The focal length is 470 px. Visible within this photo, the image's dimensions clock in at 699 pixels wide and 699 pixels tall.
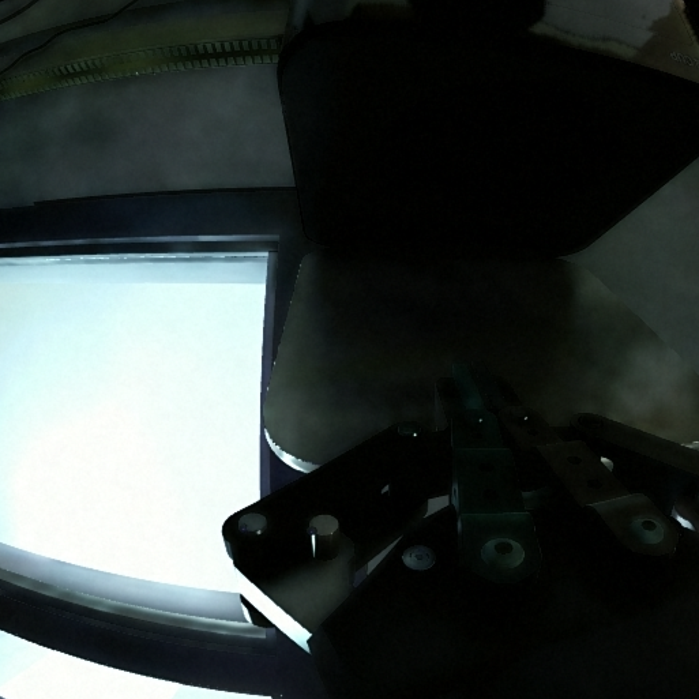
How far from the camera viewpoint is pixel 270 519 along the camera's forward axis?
0.279ft

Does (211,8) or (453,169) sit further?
(211,8)

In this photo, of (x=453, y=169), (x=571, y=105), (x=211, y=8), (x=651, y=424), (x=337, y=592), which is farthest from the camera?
(x=211, y=8)

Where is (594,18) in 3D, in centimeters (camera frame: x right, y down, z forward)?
(9.0, -12.3, 12.7)

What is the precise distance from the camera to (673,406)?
0.547 feet

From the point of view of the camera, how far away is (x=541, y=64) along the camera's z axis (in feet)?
0.443

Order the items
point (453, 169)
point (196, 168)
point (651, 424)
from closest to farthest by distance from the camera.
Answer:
point (651, 424) < point (453, 169) < point (196, 168)

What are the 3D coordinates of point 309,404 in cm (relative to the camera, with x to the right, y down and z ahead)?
(-1.5, 2.0, 17.3)

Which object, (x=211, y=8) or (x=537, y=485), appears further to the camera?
(x=211, y=8)

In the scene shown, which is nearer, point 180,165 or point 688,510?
point 688,510

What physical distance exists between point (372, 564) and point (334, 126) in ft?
1.043

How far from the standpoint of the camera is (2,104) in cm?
56.8

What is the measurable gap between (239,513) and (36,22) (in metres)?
0.917

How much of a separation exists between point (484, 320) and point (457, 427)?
0.129 meters

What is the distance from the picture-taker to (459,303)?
0.249 m

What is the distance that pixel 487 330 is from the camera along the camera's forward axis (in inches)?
8.81

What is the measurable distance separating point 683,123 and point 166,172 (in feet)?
1.791

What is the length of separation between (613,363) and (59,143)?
71.2cm

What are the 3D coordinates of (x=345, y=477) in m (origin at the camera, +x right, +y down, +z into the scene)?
(-0.001, 0.027, 0.098)

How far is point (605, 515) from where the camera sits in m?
0.068

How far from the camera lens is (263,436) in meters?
0.485

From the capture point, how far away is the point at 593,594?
0.203 ft

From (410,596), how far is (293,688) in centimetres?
49.4
